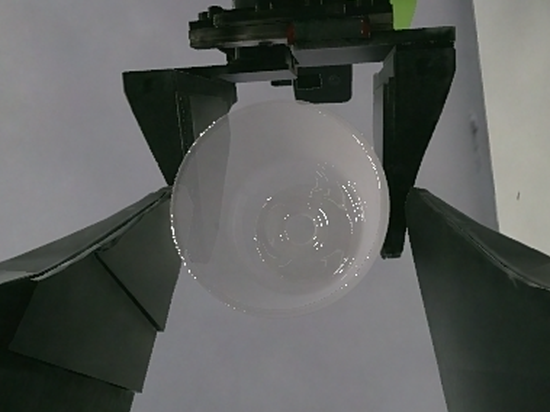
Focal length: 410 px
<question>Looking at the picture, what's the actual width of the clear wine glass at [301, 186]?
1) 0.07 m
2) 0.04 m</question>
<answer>1) 0.07 m</answer>
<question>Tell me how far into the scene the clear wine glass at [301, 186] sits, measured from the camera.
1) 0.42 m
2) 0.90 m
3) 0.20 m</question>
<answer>3) 0.20 m</answer>
